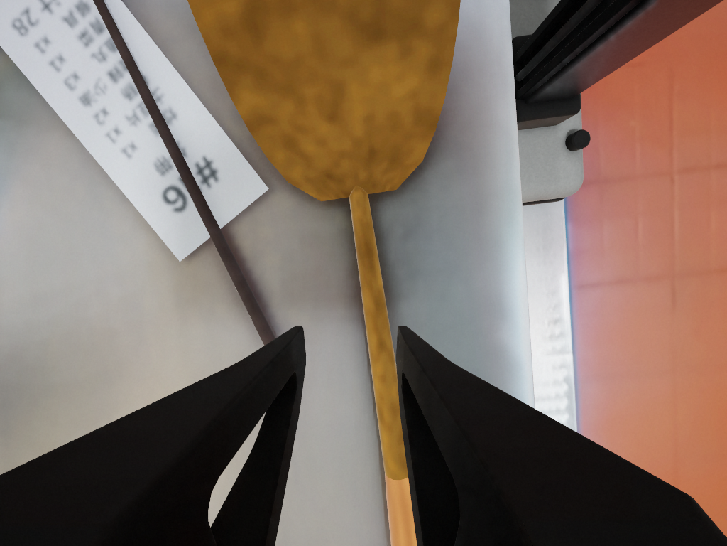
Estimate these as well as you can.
Q1. From where this photo was taken, how far away is the spot at (149,202) in millimeters? Tell me briefly.
A1. I'd estimate 156 mm.

Q2. So how far away from us is the spot at (399,371) in this picture in millimeters? Tell me briefly.
A2. It's 99 mm away.

Q3. Estimate, in the real 3D scene, the distance from the spot at (512,13) to the spot at (208,210). Answer in millimeters. Tell me briefly.
A3. My estimate is 859 mm.

Q4. How far is the spot at (522,137) located from the spot at (138,174) in millimeters? Tell me briefly.
A4. They're about 788 mm apart.

Q5. how far away is the spot at (399,371) from the spot at (368,301)
Answer in millimeters. Tell me briefly.
A5. roughly 54 mm

Q6. Find the distance between the spot at (138,174) and the camera. Answer in millimeters. Tell me briefly.
A6. 154 mm or so.

